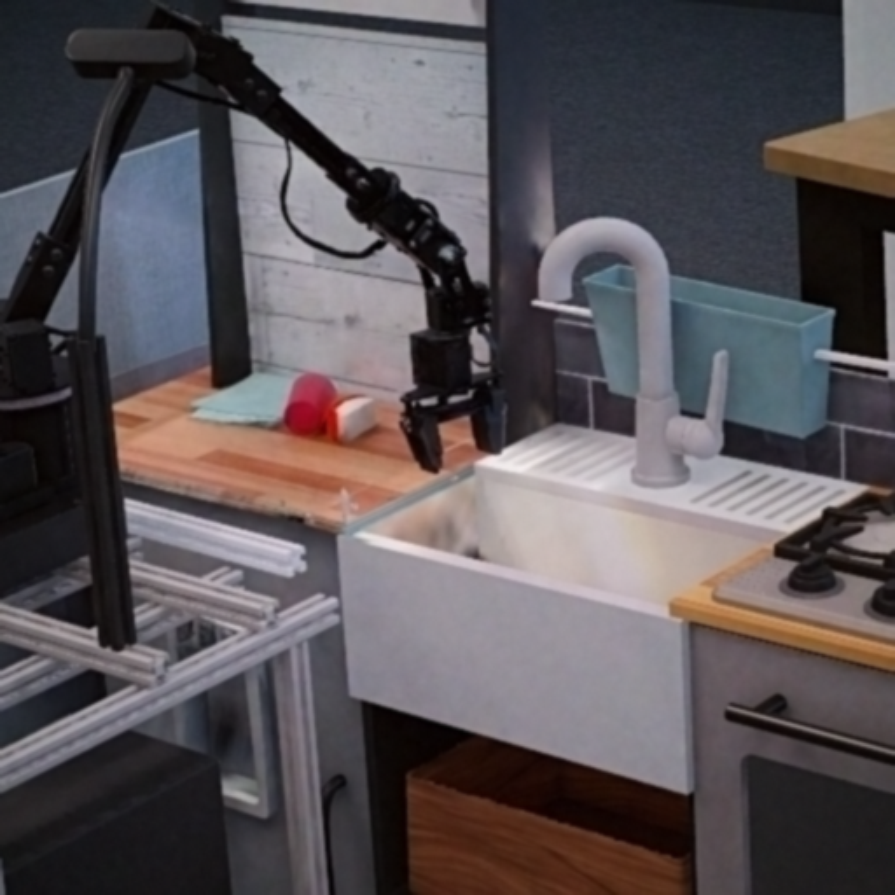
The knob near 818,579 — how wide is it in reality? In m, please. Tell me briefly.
0.03 m, roughly.

